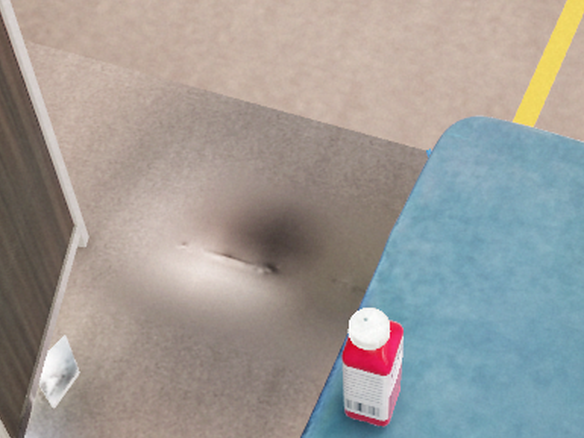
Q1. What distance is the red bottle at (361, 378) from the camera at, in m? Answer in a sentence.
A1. The z-distance from the camera to the red bottle at (361, 378) is 1.40 meters.

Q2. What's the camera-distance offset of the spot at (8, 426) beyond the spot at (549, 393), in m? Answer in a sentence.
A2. From the camera, the spot at (8, 426) is more distant than the spot at (549, 393) by 0.68 meters.

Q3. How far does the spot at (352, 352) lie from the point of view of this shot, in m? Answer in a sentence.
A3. From where the picture was taken, the spot at (352, 352) is about 1.37 meters away.

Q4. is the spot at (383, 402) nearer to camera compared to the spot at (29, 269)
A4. Yes.

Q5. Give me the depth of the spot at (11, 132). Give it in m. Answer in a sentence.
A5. The depth of the spot at (11, 132) is 2.07 meters.

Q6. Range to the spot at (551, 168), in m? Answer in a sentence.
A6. The spot at (551, 168) sits 1.68 meters from the camera.

